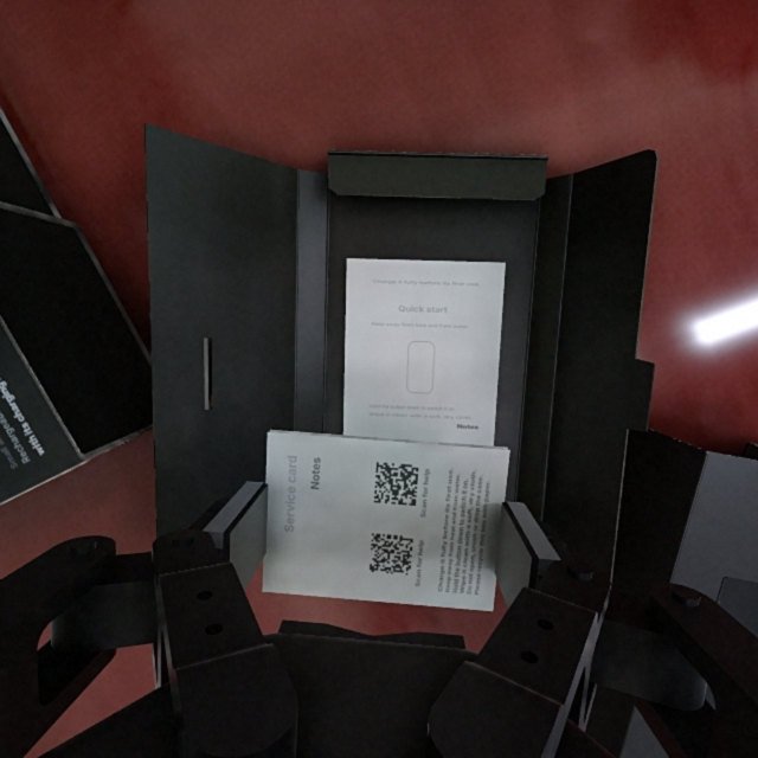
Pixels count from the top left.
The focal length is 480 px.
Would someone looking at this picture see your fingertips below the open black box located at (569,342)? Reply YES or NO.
YES
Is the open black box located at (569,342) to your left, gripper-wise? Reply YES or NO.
NO
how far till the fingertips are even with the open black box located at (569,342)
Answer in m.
0.066 m
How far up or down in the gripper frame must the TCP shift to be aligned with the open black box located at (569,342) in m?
0.051 m up
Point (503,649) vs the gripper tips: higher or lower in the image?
lower
